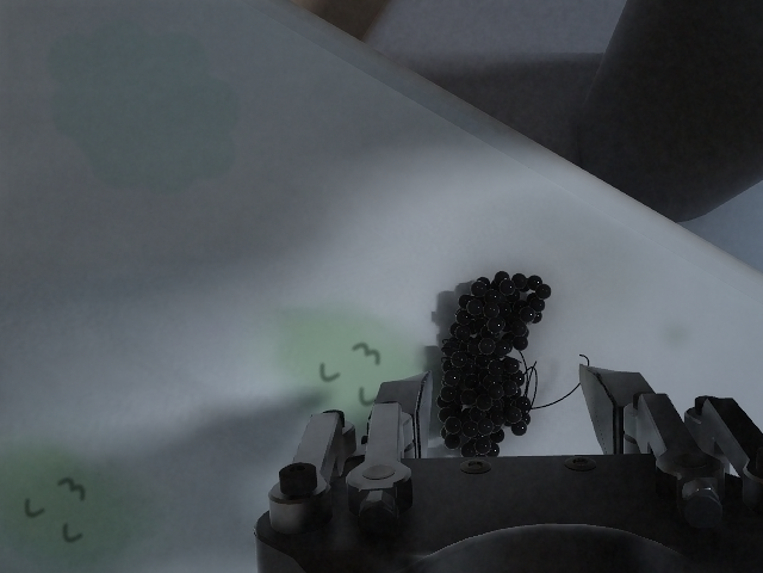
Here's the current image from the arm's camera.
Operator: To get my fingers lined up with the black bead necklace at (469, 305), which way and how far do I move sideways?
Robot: left: 1.2 cm
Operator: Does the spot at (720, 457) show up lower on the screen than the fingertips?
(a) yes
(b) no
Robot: (a)
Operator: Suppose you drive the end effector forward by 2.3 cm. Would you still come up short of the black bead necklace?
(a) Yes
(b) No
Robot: (a)
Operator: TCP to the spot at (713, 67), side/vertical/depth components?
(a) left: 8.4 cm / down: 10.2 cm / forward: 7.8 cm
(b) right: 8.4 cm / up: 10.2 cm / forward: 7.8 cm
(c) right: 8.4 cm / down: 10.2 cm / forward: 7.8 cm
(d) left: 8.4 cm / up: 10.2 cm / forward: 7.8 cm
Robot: (b)
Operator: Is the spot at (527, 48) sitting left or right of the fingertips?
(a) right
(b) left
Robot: (a)
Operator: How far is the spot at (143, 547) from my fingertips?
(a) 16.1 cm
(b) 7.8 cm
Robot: (a)
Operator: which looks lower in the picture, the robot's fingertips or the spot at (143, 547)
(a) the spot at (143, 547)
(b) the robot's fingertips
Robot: (a)
